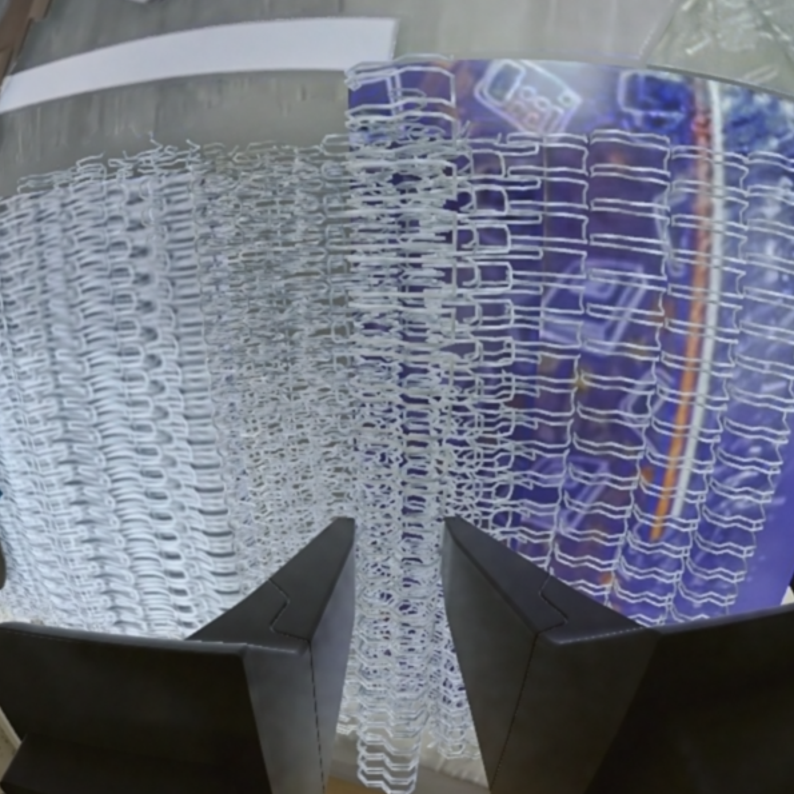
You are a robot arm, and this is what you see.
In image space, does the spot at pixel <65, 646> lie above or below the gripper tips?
below
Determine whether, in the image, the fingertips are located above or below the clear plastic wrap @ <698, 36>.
below
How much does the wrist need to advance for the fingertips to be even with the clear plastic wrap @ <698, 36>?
1.2cm
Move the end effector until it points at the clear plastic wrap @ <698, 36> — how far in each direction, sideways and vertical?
7.5cm right, 12.7cm up
